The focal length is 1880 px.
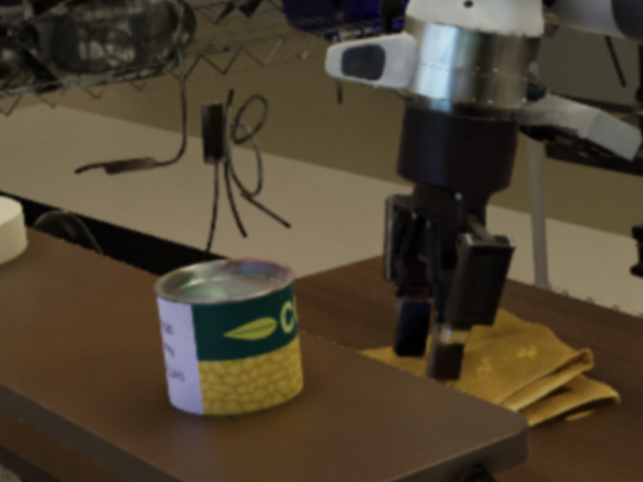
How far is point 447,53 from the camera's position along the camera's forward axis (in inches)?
45.48

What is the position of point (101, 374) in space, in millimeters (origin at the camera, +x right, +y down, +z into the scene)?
(-109, 66, 938)

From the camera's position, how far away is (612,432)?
1.146 metres

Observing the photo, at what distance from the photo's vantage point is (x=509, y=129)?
1181 mm

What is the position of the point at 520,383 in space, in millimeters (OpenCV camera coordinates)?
(126, 91, 1190)

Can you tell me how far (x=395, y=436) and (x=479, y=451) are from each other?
0.134ft

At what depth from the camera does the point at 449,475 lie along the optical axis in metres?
0.796

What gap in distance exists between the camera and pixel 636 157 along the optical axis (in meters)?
1.554

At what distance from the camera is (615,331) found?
132.7 cm

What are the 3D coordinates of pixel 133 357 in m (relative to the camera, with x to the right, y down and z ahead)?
(-0.095, 0.059, 0.958)

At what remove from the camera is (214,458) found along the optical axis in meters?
0.819

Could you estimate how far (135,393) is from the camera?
907 mm

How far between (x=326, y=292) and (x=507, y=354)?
276 millimetres

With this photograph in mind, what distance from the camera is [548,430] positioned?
1157 mm
